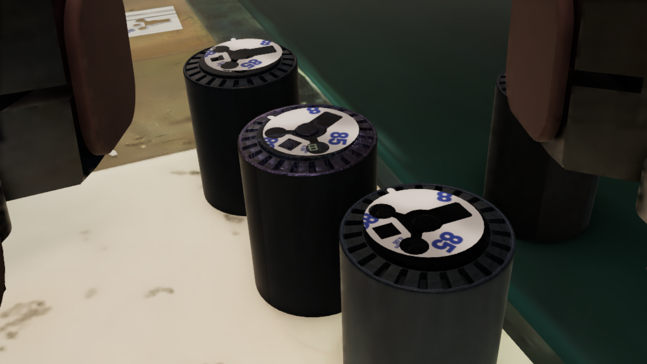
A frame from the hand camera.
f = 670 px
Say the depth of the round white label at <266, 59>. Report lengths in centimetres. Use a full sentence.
In this image, the depth of the round white label at <266, 59> is roughly 34.9 cm.
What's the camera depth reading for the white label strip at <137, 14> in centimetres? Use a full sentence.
From the lens, the white label strip at <137, 14> is about 65.3 cm away.
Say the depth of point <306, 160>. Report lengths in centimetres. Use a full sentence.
The camera is separated from point <306, 160> by 27.5 cm.
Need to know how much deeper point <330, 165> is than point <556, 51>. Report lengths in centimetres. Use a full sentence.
Taking point <556, 51> as the reference, point <330, 165> is farther away by 16.4 cm.
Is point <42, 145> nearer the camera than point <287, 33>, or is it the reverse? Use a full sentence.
Between point <42, 145> and point <287, 33>, the one more in the foreground is point <42, 145>.
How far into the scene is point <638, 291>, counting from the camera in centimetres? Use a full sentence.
Point <638, 291> sits 33.9 cm from the camera.
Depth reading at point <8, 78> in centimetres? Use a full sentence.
The camera's distance to point <8, 78> comes out to 10.5 cm.
